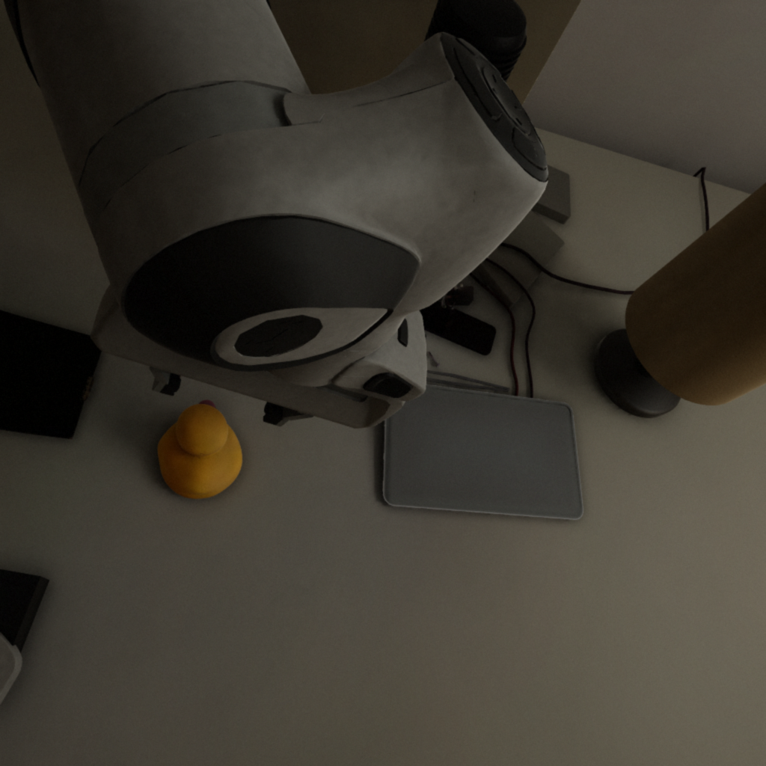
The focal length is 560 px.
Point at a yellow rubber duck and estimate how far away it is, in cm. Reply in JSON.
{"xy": [207, 464], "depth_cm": 46.9}
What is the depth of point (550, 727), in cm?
48.2
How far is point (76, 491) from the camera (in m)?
0.46
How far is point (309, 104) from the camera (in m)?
0.18
